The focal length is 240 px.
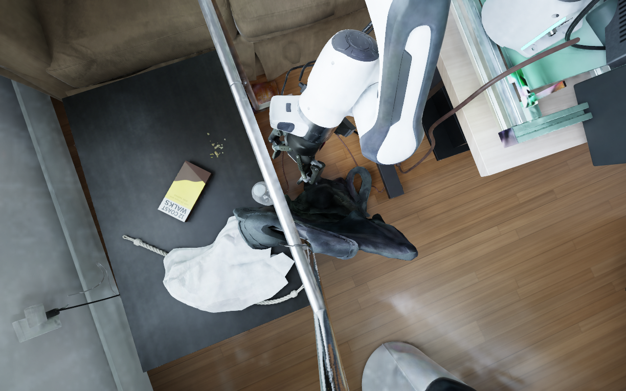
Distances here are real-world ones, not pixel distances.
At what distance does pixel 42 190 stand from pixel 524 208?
231.4cm

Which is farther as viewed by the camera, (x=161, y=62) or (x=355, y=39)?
(x=161, y=62)

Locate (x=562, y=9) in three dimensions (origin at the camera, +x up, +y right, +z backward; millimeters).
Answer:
(332, 444, -428)

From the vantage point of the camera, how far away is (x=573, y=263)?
1.285 metres

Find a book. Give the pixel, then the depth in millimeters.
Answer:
[181,204], 748 millimeters

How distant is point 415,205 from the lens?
1267mm

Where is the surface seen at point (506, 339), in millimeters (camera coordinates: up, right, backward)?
(-744, 996, -1238)

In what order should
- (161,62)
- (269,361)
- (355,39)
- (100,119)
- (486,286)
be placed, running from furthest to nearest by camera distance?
(486,286)
(269,361)
(161,62)
(100,119)
(355,39)

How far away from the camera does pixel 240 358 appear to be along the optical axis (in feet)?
3.839

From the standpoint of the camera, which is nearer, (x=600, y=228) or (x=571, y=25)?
(x=571, y=25)

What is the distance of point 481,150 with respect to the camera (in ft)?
1.782

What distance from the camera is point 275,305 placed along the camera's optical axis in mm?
759

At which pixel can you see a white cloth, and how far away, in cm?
(193, 274), 68.2 cm

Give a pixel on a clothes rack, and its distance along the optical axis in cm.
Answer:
[223, 41], 38.5 cm

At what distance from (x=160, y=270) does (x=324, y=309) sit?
0.630m

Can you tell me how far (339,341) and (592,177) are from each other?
5.387 ft

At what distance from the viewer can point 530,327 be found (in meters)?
1.249

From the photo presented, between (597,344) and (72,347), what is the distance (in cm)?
243.4

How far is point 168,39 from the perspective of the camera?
2.698ft

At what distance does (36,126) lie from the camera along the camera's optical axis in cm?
108.5

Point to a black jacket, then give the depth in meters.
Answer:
(326, 206), 1.122 meters
